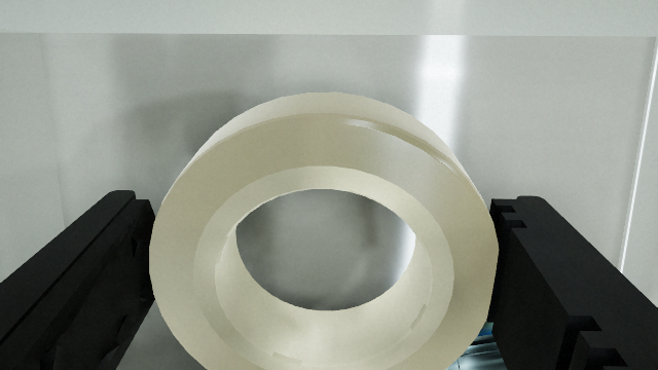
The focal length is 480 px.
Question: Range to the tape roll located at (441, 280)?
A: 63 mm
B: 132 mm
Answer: A: 63 mm

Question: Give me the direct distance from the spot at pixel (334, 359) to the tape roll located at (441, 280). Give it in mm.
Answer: 21 mm.

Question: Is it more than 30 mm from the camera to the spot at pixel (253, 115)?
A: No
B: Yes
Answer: B: Yes

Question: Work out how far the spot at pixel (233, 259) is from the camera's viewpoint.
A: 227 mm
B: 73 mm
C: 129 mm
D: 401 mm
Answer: B: 73 mm

